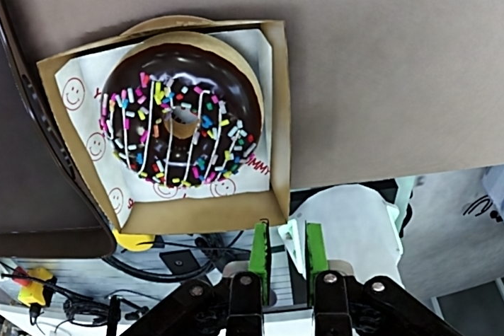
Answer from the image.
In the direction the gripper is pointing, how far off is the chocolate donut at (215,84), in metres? Approx. 0.015 m.
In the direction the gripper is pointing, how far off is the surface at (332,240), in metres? Approx. 0.177 m.
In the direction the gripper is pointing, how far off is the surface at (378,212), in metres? Approx. 0.219 m.
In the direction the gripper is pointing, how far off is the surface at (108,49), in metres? Approx. 0.038 m.
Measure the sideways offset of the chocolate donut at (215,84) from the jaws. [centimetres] Approximately 3.4 cm to the left.
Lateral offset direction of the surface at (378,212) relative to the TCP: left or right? From what I can see, right.
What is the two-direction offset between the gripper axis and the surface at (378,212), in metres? Move the gripper 0.127 m to the right and 0.122 m down.
